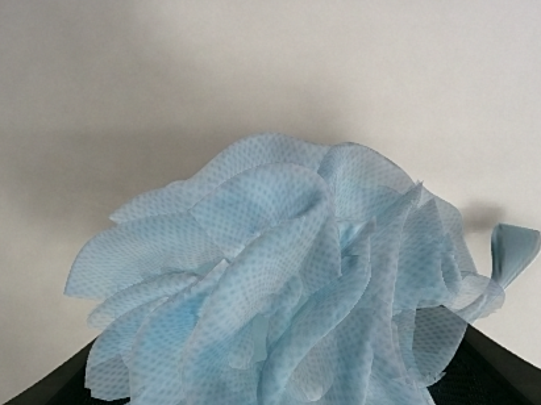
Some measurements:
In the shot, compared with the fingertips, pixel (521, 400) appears lower.
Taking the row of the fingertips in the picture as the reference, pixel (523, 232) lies above it.
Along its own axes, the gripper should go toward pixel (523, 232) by 0.102 meters right and 0.021 meters up.
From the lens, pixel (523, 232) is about 0.141 meters away.
